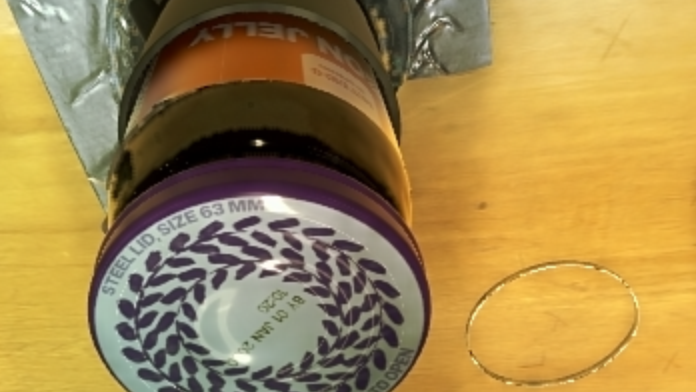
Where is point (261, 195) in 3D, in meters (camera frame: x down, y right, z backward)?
(0.000, -0.015, -0.109)

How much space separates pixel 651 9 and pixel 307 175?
18.6 centimetres

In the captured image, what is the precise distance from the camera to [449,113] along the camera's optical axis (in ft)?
0.855

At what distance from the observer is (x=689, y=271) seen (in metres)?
0.323

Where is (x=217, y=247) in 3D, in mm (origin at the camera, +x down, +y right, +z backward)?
(9, -23, -115)

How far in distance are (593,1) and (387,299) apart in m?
0.165

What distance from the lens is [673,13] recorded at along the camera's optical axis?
0.811ft

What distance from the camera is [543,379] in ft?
1.168

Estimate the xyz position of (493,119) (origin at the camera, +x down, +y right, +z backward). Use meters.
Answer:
(-0.031, 0.055, -0.264)

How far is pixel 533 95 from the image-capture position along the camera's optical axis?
260 mm

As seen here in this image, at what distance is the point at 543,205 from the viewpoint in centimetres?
29.2

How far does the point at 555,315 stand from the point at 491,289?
1.47 inches

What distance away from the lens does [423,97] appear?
0.837 ft

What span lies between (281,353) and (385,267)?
0.030 m

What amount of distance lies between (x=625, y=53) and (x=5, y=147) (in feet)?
0.789

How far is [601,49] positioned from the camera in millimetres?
252

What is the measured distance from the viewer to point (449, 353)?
1.111 feet
